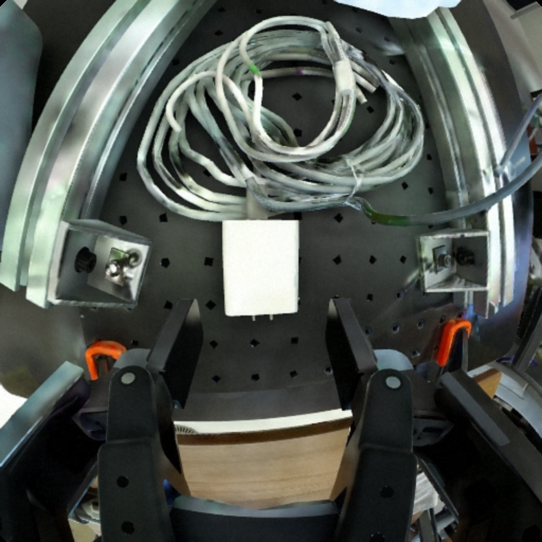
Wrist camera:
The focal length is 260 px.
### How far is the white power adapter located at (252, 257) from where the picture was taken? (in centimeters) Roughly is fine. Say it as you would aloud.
Thirteen centimetres.

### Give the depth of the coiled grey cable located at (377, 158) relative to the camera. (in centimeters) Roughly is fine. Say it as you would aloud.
Thirteen centimetres.

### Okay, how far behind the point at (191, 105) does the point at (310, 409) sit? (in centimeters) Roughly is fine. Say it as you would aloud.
Seven centimetres.

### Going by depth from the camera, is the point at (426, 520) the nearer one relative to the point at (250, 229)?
Nope.

